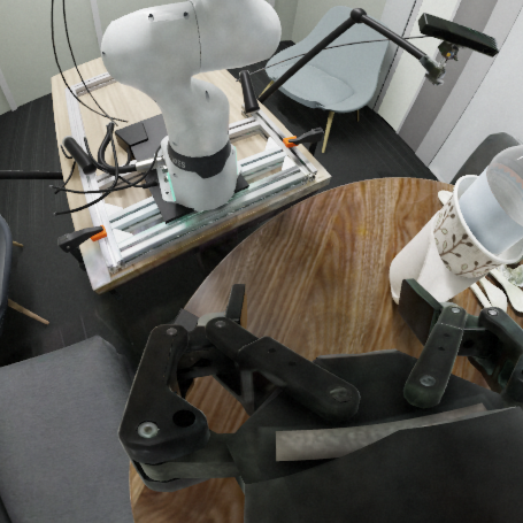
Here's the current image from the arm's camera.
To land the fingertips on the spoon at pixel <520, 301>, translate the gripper 33.9 cm to the right, 11.1 cm down and 13.3 cm forward.
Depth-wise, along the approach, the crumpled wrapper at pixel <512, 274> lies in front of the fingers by 15.8 cm.
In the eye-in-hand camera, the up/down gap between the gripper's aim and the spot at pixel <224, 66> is 19.6 cm up.
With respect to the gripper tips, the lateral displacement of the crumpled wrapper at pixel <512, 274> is 33.1 cm to the right.
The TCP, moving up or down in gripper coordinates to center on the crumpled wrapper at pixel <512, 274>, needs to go 7.7 cm down.
